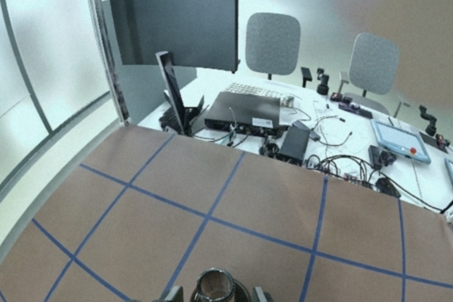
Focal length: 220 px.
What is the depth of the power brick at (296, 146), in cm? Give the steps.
Actual size ≈ 8.5 cm
Opposite edges: (282, 142), (306, 149)
Apparent size = √((306 - 282)² + (149 - 142)²) = 25 px
Distance from the camera = focal length · actual size / apparent size = 220 · 8.5 / 25 = 74.8 cm
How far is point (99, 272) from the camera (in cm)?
37.7
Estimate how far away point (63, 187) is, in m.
0.532
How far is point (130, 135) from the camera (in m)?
0.686
